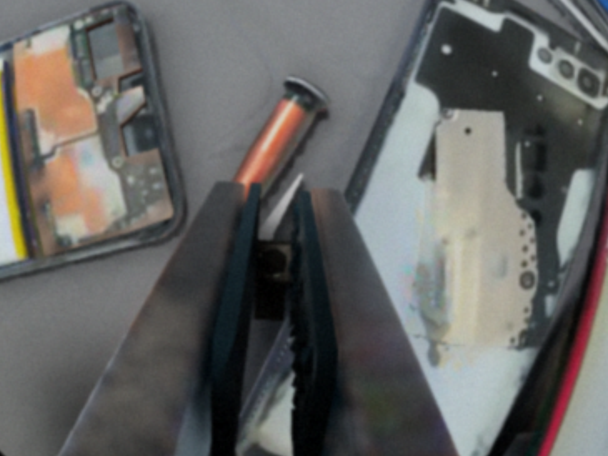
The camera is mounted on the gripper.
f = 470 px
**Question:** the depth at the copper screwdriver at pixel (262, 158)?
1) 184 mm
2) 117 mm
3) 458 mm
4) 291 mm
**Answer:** 2)

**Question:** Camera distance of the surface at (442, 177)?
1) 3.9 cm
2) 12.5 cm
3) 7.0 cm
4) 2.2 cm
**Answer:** 2)

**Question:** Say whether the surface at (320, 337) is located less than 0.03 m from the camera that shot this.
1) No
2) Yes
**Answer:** 1)

